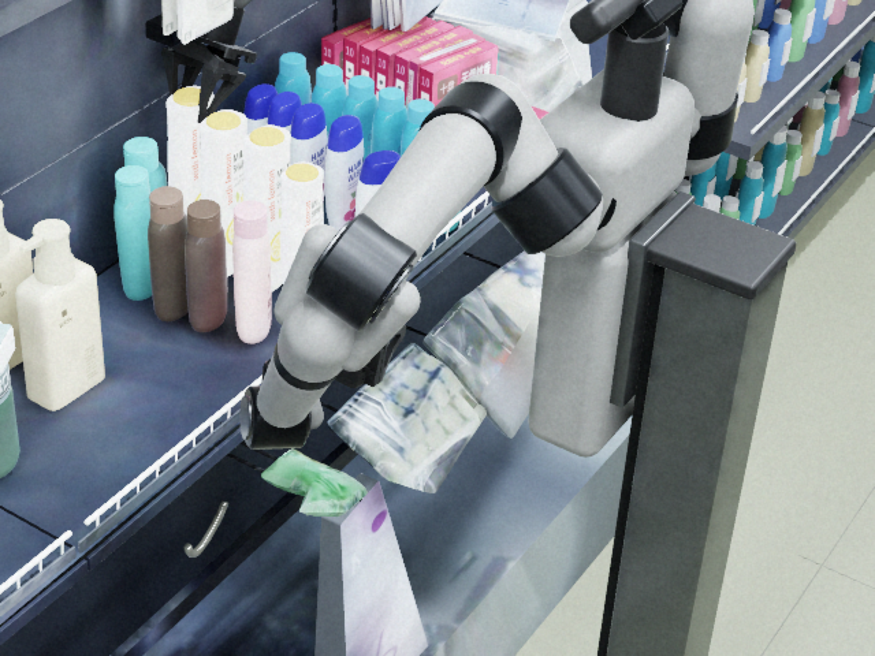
Q: I'd like the distance from the camera to the brown bottle at pixel <201, 309>. I need it in metres. Roughly is fine.
A: 2.1 metres
Q: I'd like the distance from the camera to the pink bottle at pixel <259, 317>. I need it in metres. Roughly is fine.
A: 2.1 metres
Q: 0.1 metres: is the brown bottle at pixel <201, 309> wider than that?
A: No
Q: i wonder if the pink bottle at pixel <259, 317> is wider than 0.02 metres
A: Yes
